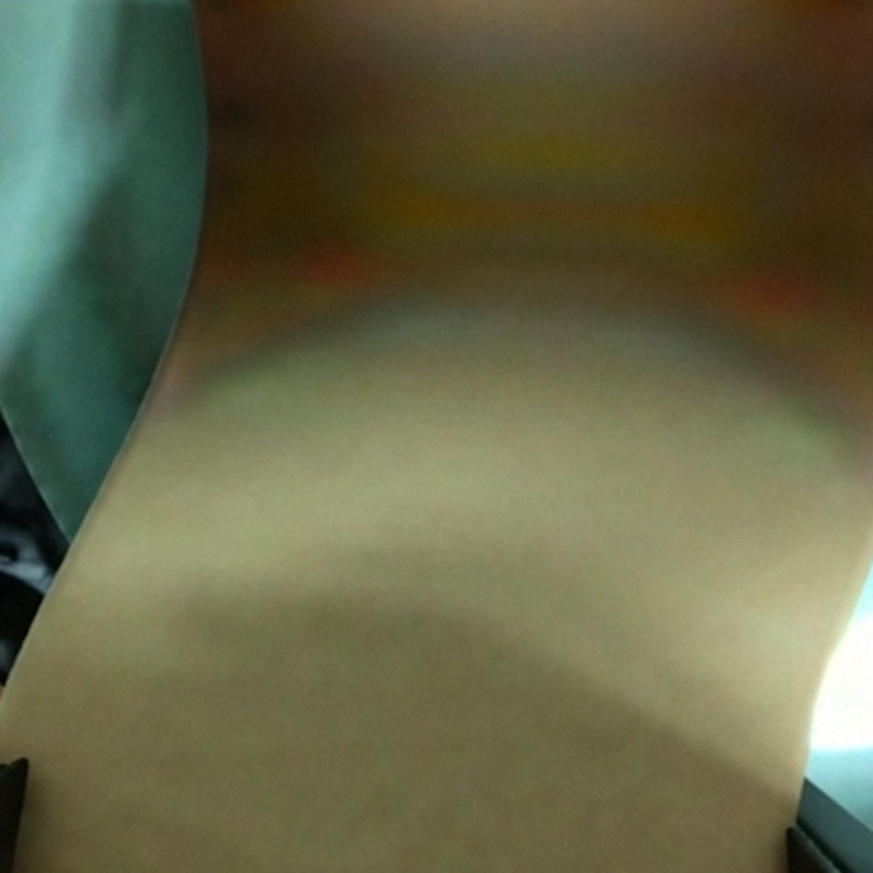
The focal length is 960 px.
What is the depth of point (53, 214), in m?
0.119
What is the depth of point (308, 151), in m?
0.086
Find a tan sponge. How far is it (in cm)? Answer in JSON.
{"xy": [481, 718], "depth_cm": 7.4}
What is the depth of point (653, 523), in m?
0.076
